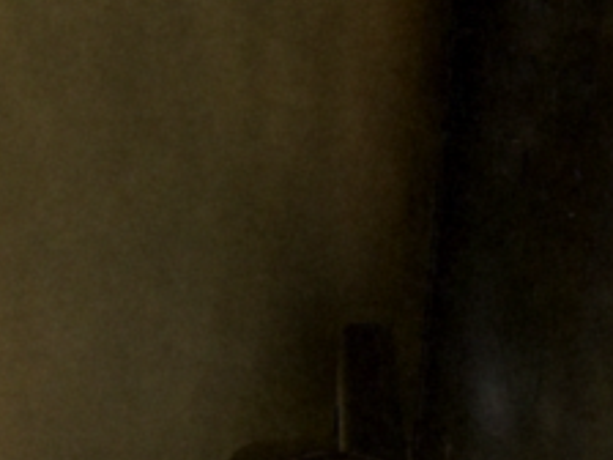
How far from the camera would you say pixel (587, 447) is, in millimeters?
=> 168 millimeters
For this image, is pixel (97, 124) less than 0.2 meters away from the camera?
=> yes
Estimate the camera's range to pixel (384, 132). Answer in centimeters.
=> 16.6 centimeters
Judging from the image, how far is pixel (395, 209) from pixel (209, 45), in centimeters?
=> 4.2 centimeters
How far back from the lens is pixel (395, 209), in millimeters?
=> 174 millimeters
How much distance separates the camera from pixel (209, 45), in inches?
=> 5.6 inches
